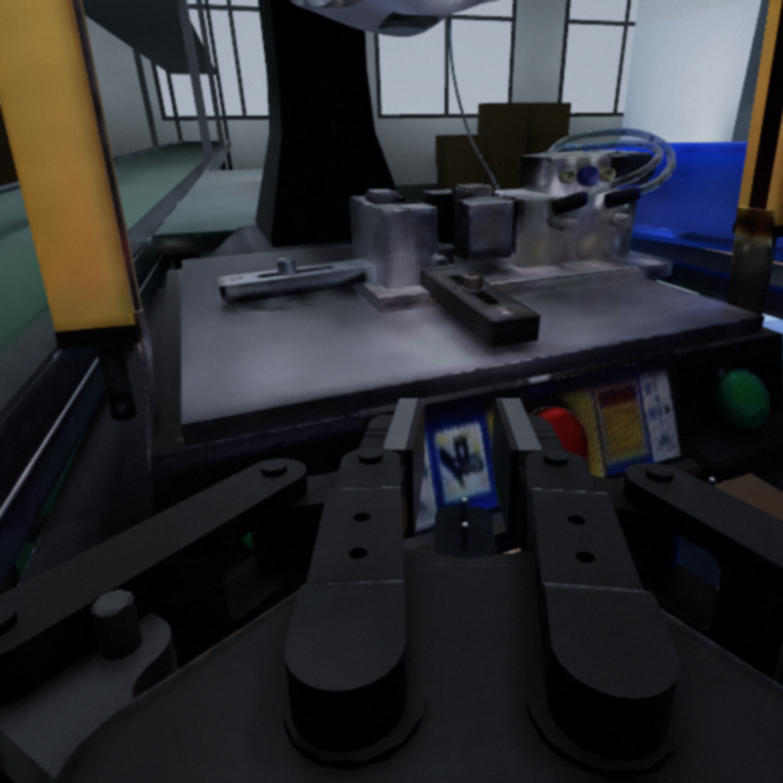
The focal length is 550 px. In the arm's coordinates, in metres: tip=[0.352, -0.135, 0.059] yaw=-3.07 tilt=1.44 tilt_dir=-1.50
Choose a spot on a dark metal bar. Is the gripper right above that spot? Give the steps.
Dark metal bar: pixel (521, 325)
Where the gripper would land: (453, 713)
Error right in the picture ≈ 0.038 m
Error up in the picture ≈ 0.161 m
Picture right, in the arm's axes = (cos(yaw), sin(yaw)) = (cos(-3.07), sin(-3.07)) = (-0.997, -0.072)
Picture up, in the arm's axes = (-sin(yaw), cos(yaw)) = (0.072, -0.997)
Move = error right × picture right + error up × picture up = 0.038 × (-0.997, -0.072) + 0.161 × (0.072, -0.997) = (-0.026, -0.163) m
New position = tip + move = (0.352, -0.135) + (-0.026, -0.163) = (0.326, -0.298) m
Distance to move = √((-0.026)² + (-0.163)²) = 0.165 m
Lined up (within 0.02 m)? 0.165 ≥ 0.02, so no
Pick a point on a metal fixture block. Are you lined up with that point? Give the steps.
Metal fixture block: pixel (382, 231)
Where the gripper would land: (453, 713)
Error right in the picture ≈ -0.048 m
Error up in the picture ≈ 0.254 m
Picture right, in the arm's axes = (cos(yaw), sin(yaw)) = (cos(-3.07), sin(-3.07)) = (-0.997, -0.072)
Picture up, in the arm's axes = (-sin(yaw), cos(yaw)) = (0.072, -0.997)
Move = error right × picture right + error up × picture up = -0.048 × (-0.997, -0.072) + 0.254 × (0.072, -0.997) = (0.066, -0.250) m
New position = tip + move = (0.352, -0.135) + (0.066, -0.250) = (0.418, -0.385) m
Distance to move = √(0.066² + (-0.250)²) = 0.259 m
Lined up (within 0.02 m)? 0.259 ≥ 0.02, so no
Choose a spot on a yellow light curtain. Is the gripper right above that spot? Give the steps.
Yellow light curtain: pixel (42, 68)
Where the gripper would land: (453, 713)
Error right in the picture ≈ -0.158 m
Error up in the picture ≈ 0.107 m
Picture right, in the arm's axes = (cos(yaw), sin(yaw)) = (cos(-3.07), sin(-3.07)) = (-0.997, -0.072)
Picture up, in the arm's axes = (-sin(yaw), cos(yaw)) = (0.072, -0.997)
Move = error right × picture right + error up × picture up = -0.158 × (-0.997, -0.072) + 0.107 × (0.072, -0.997) = (0.165, -0.095) m
New position = tip + move = (0.352, -0.135) + (0.165, -0.095) = (0.517, -0.230) m
Distance to move = √(0.165² + (-0.095)²) = 0.190 m
Lined up (within 0.02 m)? 0.190 ≥ 0.02, so no
